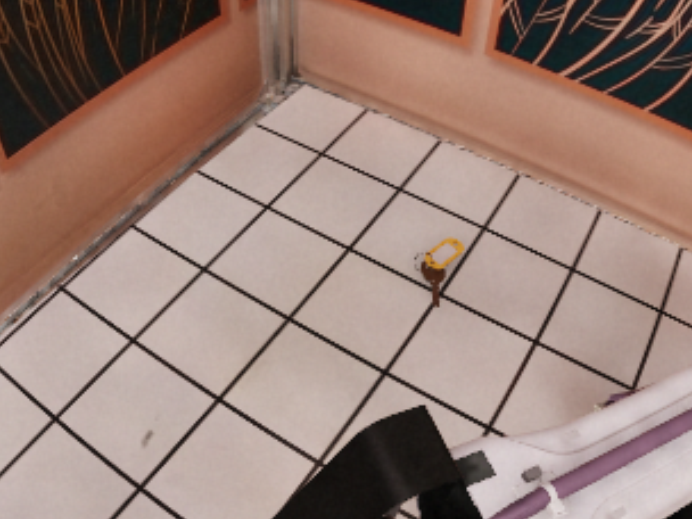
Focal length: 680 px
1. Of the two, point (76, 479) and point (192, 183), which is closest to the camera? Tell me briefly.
Between point (192, 183) and point (76, 479), the nearer to the camera turns out to be point (76, 479).
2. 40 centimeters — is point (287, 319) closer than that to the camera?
No.
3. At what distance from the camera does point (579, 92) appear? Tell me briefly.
Relative to the camera, point (579, 92) sits at a depth of 68.1 centimeters.
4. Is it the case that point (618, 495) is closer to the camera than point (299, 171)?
Yes.
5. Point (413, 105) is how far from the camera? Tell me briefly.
The camera is separated from point (413, 105) by 82.8 centimeters.
